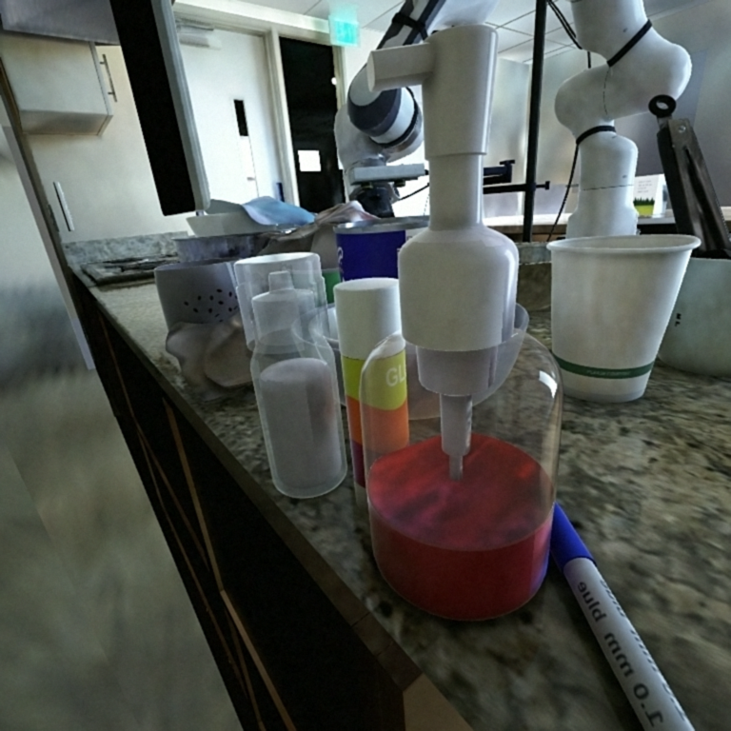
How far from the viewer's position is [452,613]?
143 millimetres

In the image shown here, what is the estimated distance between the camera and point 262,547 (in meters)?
0.330

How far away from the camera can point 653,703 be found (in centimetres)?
11.0

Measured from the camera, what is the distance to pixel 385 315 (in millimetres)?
164

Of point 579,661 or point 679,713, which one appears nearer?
point 679,713

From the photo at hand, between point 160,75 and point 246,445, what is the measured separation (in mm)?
205

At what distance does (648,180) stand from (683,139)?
78.54 inches

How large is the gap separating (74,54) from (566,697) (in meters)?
2.248

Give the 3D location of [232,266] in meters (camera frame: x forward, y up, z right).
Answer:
(0.404, 0.099, -0.133)

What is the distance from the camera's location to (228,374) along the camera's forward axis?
343mm

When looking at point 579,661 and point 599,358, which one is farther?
point 599,358

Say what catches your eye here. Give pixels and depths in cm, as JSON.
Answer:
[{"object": "clear pump bottle", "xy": [446, 542], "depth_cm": 13.2}, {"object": "marker pen", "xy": [602, 616], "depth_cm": 13.3}, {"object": "utensil", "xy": [701, 202], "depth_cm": 34.0}, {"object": "clear container", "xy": [272, 331], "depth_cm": 18.2}, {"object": "white cup", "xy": [602, 351], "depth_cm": 27.2}]

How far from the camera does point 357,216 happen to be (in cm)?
40.1

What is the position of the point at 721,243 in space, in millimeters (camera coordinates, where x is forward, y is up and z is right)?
(329, 100, 291)

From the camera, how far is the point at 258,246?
19.57 inches

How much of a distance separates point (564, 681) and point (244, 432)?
8.99 inches

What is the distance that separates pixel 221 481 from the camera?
39.1 cm

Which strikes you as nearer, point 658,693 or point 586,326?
point 658,693
